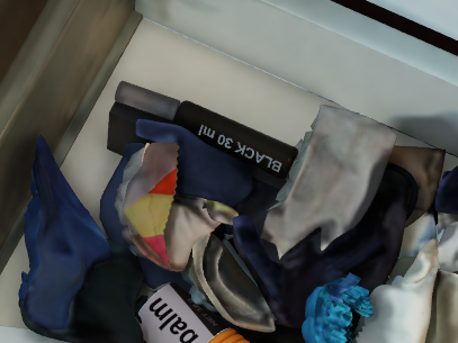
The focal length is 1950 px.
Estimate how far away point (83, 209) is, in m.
0.984
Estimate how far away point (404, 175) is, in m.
0.976
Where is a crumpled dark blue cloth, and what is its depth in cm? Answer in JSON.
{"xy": [52, 279], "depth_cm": 95.5}
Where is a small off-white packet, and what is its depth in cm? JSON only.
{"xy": [391, 319], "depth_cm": 93.2}
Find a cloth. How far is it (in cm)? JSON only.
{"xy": [152, 180], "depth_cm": 94.0}
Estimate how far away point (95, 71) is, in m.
1.033
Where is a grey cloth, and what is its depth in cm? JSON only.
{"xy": [350, 145], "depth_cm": 95.5}
